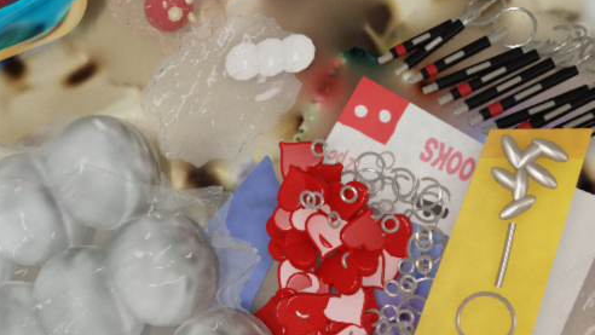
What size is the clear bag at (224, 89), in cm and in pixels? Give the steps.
Real size ≈ 10.0 cm
Edges: (158, 141), (295, 34)
Apparent size = √((295 − 158)² + (141 − 34)²) = 174 px
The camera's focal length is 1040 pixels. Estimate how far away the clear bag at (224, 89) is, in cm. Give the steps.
Depth = focal length × real size / apparent size = 1040 × 10.0 / 174 = 59.8 cm
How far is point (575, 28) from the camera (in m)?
0.575
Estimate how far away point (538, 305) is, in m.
0.550
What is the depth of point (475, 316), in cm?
55.5
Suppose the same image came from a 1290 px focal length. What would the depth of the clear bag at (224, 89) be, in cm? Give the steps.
Depth = focal length × real size / apparent size = 1290 × 10.0 / 174 = 74.1 cm
